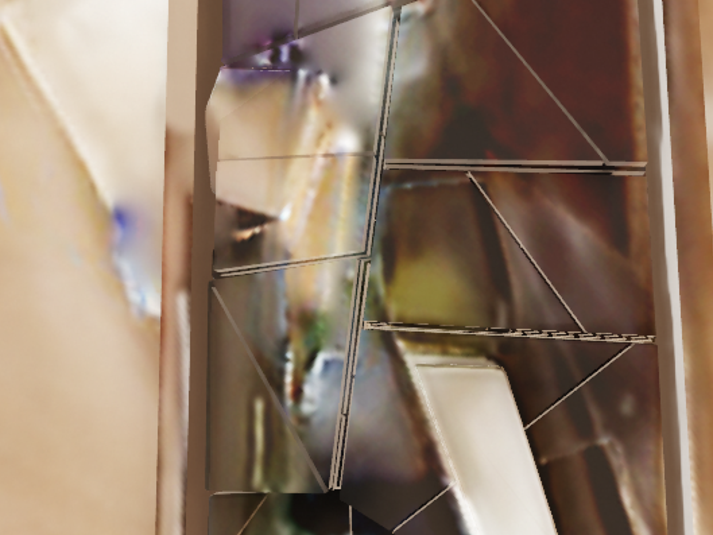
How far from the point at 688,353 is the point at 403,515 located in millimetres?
53

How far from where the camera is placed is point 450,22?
0.468 ft

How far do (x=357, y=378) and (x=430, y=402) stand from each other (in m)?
0.01

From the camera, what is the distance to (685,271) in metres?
0.13

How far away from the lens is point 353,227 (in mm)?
141

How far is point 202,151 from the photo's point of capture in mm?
148

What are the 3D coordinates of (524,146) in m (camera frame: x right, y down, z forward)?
(0.028, -0.020, 0.138)

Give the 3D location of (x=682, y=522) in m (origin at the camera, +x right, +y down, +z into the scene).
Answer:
(0.053, 0.041, 0.131)

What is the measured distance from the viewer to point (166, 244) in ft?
0.47

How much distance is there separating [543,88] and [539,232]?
24 mm

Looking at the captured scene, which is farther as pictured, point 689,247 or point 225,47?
point 225,47

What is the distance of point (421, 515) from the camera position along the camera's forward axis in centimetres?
13.4

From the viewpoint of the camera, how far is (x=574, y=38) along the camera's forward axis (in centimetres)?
13.9

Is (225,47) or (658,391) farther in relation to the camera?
(225,47)

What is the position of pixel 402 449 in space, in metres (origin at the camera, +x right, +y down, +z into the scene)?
(0.008, 0.031, 0.136)

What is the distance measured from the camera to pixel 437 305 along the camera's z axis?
0.458ft

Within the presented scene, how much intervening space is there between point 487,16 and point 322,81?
30 millimetres

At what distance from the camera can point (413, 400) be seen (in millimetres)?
137

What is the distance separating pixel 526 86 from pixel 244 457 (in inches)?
3.14
